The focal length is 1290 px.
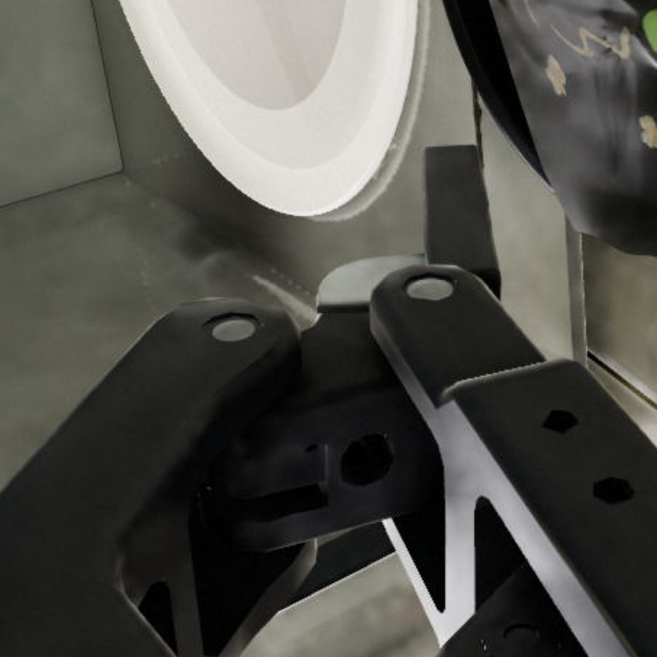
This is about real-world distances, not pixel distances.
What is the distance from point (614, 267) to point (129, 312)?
22.5cm

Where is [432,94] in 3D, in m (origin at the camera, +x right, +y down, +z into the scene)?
(0.034, -0.077, 0.421)

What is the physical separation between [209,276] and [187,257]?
0.026 metres

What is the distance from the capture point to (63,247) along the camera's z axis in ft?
2.142

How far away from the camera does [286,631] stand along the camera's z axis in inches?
15.03

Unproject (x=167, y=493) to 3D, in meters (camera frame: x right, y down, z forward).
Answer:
(-0.012, 0.012, 0.101)

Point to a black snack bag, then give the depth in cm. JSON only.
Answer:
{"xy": [654, 15], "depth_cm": 26.3}

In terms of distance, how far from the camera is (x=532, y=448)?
0.093 metres

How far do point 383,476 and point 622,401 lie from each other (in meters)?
0.368

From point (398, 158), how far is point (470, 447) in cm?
36.7

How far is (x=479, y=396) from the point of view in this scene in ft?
0.326

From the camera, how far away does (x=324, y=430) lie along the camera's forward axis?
0.393 ft

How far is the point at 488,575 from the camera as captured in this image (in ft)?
0.346

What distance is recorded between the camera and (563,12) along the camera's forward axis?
293mm

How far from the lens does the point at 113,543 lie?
0.309 feet
